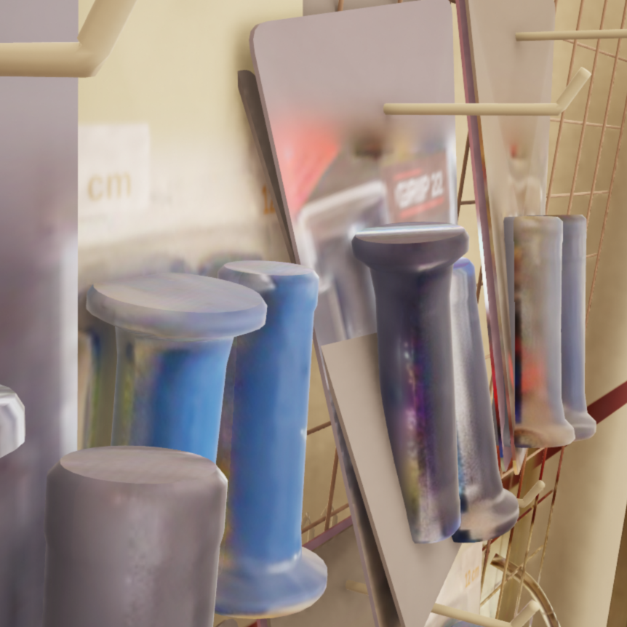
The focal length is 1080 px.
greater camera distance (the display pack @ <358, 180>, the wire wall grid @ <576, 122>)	the wire wall grid
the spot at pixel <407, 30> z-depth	16.6 inches
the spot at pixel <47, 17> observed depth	8.4 inches
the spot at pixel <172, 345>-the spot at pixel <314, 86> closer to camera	the spot at pixel <172, 345>
